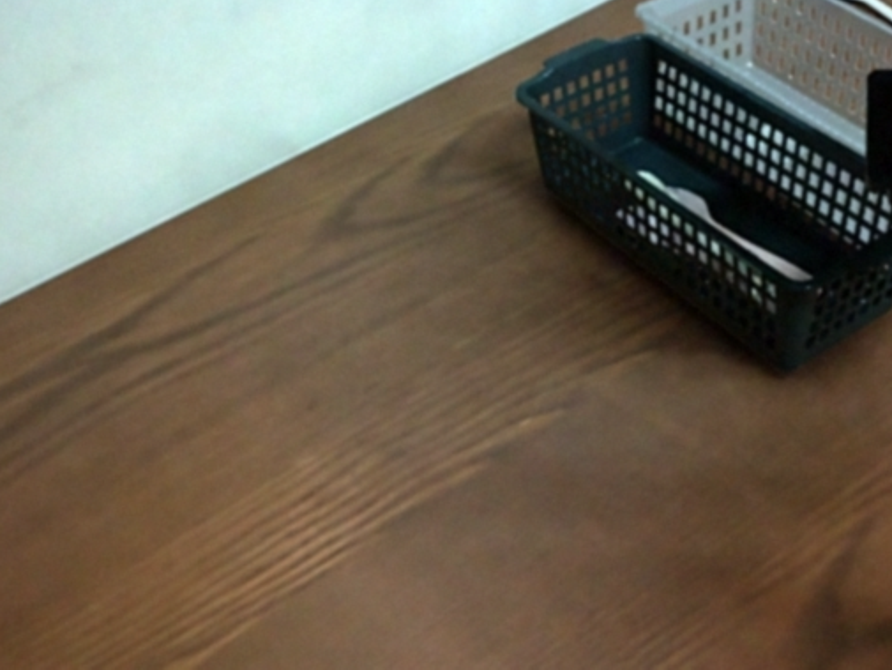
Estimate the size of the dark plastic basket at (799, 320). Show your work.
Physical size ≈ 29.8 cm
Edges: (551, 56), (885, 312)
Size in the image = sqrt((885 - 551)^2 + (312 - 56)^2) = 421 px
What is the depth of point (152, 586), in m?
0.731
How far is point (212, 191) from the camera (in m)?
1.004
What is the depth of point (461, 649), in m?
0.688
